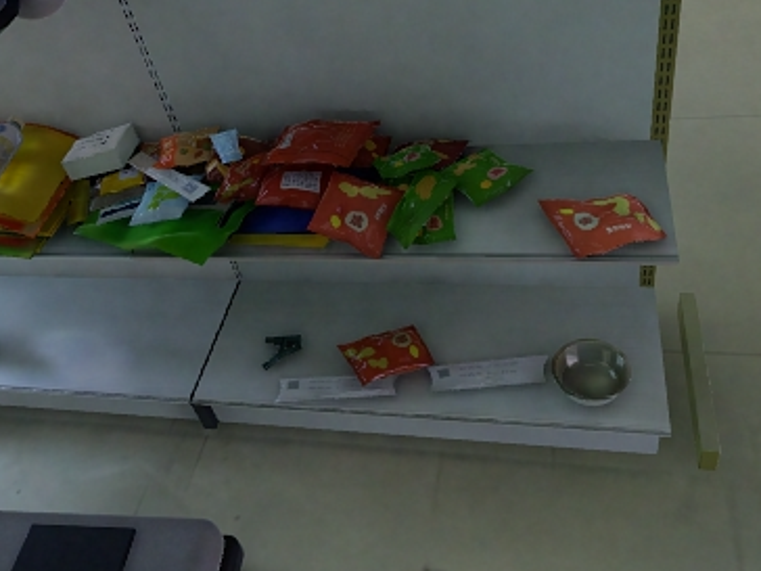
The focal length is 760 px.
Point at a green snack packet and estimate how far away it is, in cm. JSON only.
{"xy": [435, 191], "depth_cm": 123.5}
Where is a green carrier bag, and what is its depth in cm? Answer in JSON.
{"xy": [182, 231], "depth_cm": 131.5}
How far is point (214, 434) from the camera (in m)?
1.61
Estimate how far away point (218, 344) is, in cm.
163.9
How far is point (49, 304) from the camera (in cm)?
184.6
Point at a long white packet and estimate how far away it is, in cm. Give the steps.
Position in the image: (504, 371)
Opposite edges: (432, 378), (543, 368)
Size in pixels = √((543 − 432)² + (378 − 368)²) = 111 px
Real size ≈ 20.7 cm
Depth = focal length × real size / size in pixels = 760 × 20.7 / 111 = 141.7 cm
